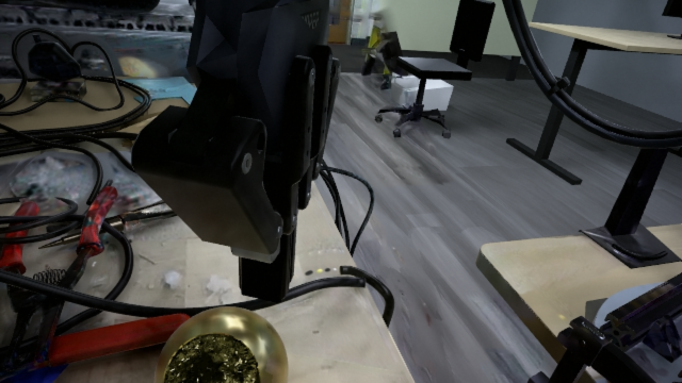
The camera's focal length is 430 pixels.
Question: Pixel (229, 264) is how far from the camera (inches)? A rough figure will do. Answer in JSON.
Answer: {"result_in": 14}

Question: Depth reading at pixel (241, 29) (inches)? A rough figure will do. Answer in JSON.
Answer: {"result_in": 4}

Question: Depth of the pliers at pixel (27, 305) from the viewer (inches)? A rough figure will do. Answer in JSON.
Answer: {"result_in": 11}

